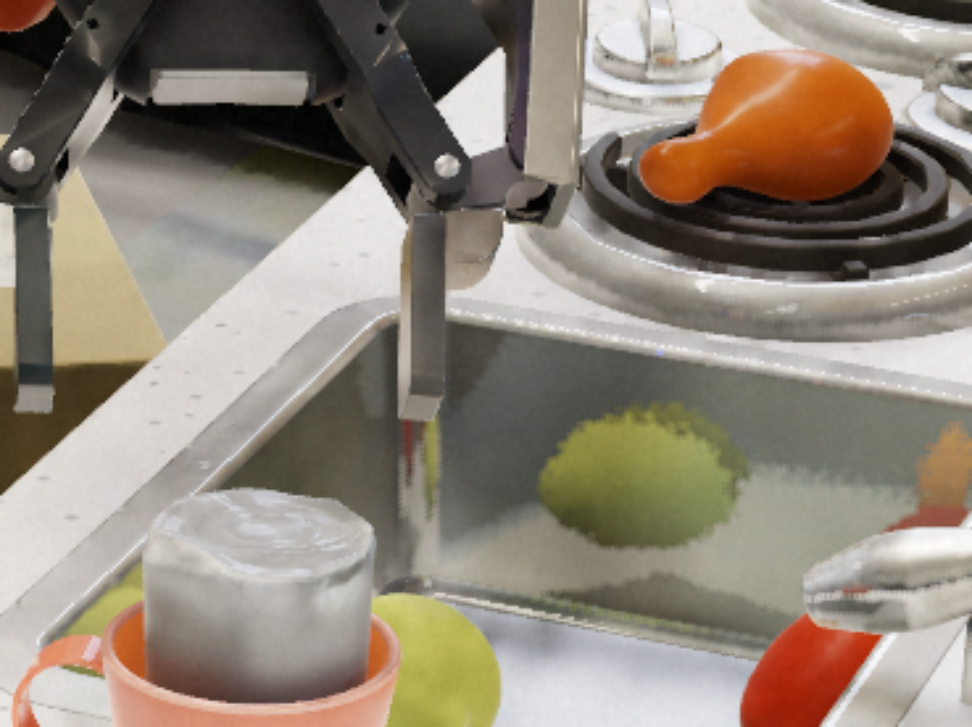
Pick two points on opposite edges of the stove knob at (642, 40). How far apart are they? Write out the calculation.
True span ≈ 3.5 cm
Edge pixels: (592, 40), (721, 40)
Apparent span = 721 - 592 = 129 px
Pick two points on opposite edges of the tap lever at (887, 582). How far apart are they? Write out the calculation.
True span ≈ 2.1 cm
Edge pixels: (887, 532), (887, 634)
Apparent span = 634 - 532 = 102 px
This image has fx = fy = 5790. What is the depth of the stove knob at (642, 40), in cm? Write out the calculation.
Distance from the camera = focal length · true span / apparent span = 5790 · 3.5 / 129 = 157.1 cm
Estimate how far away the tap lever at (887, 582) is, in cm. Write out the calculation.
Distance from the camera = focal length · true span / apparent span = 5790 · 2.1 / 102 = 119.2 cm
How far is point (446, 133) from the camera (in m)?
1.119
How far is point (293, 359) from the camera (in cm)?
136.4
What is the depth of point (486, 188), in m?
1.123
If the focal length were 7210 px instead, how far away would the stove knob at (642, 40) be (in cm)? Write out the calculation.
Distance from the camera = focal length · true span / apparent span = 7210 · 3.5 / 129 = 195.6 cm
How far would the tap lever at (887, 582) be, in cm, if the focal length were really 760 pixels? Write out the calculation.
Distance from the camera = focal length · true span / apparent span = 760 · 2.1 / 102 = 15.6 cm
